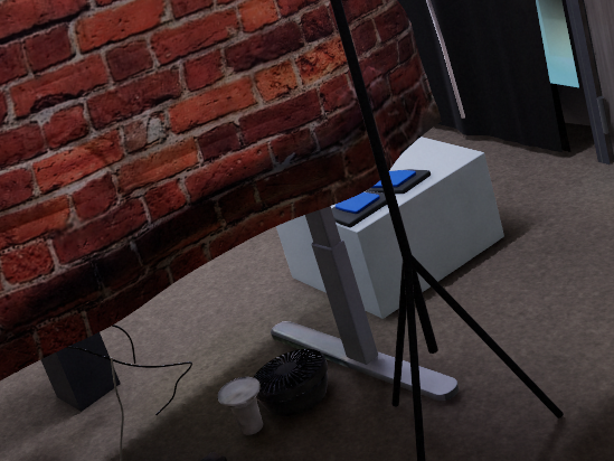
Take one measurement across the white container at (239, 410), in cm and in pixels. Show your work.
Actual size ≈ 13.4 cm
Endpoints: (238, 378), (241, 431)
Apparent size = √((241 − 238)² + (431 − 378)²) = 53 px
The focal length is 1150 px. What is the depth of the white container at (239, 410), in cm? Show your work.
Depth = focal length × actual size / apparent size = 1150 × 13.4 / 53 = 290.8 cm
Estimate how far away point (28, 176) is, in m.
1.97
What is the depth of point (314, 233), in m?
2.90
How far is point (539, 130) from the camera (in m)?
3.82
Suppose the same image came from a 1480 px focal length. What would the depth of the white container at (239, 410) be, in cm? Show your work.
Depth = focal length × actual size / apparent size = 1480 × 13.4 / 53 = 374.2 cm
